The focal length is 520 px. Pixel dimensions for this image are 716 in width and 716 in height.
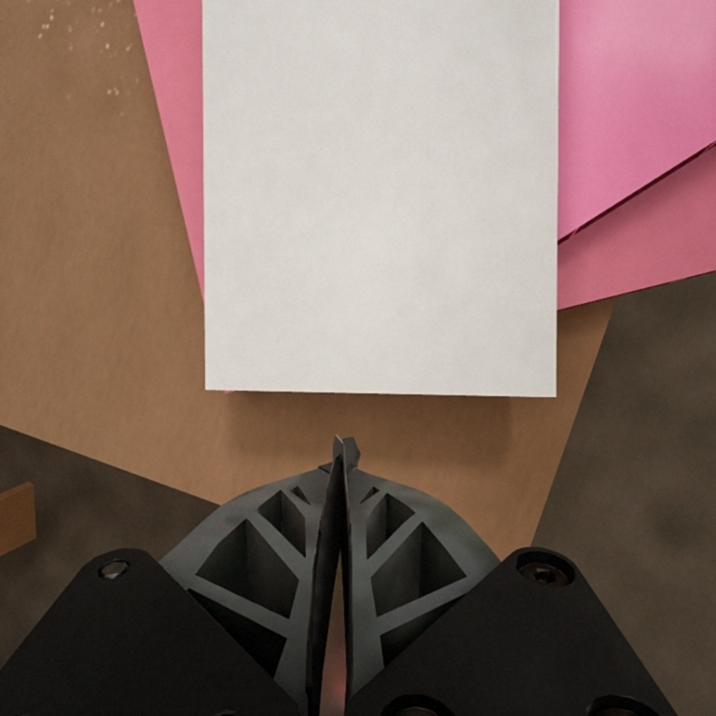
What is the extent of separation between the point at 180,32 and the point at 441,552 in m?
0.21

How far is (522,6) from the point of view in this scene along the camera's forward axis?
0.14m

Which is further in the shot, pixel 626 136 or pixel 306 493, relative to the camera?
pixel 626 136

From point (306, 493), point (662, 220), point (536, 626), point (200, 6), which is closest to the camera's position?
point (536, 626)

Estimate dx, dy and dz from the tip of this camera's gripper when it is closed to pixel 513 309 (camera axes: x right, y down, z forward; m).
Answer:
(0.048, -0.036, 0.018)

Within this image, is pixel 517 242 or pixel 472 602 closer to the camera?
pixel 472 602

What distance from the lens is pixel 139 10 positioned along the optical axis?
20.3 centimetres

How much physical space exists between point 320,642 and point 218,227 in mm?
125

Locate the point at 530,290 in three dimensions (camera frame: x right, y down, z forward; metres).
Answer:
(0.046, -0.018, 0.140)

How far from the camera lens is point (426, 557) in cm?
7.7

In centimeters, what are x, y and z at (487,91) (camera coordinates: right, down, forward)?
(3.5, -7.3, 14.1)

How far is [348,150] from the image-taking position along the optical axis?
15.1cm

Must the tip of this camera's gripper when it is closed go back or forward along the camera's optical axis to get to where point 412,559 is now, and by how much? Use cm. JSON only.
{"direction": "back", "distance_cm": 4.7}

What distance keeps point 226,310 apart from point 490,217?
0.273ft

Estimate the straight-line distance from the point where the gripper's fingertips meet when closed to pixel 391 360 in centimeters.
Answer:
3.8

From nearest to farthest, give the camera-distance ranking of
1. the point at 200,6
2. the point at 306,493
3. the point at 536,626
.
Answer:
the point at 536,626, the point at 306,493, the point at 200,6

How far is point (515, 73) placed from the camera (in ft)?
0.46

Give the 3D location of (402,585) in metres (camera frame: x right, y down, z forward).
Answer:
(0.006, 0.032, 0.074)

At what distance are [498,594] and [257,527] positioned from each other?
0.04m

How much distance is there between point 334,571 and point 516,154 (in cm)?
11.5

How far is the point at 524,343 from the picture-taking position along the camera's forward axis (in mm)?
141

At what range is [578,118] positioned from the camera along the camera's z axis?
0.15 metres

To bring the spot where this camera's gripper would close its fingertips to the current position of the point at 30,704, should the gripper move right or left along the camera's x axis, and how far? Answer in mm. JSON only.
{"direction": "left", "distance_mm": 18}

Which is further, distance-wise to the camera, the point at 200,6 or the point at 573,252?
the point at 200,6

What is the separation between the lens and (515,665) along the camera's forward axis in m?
0.04

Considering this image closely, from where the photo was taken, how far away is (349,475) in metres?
0.10

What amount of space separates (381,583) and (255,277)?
111 mm
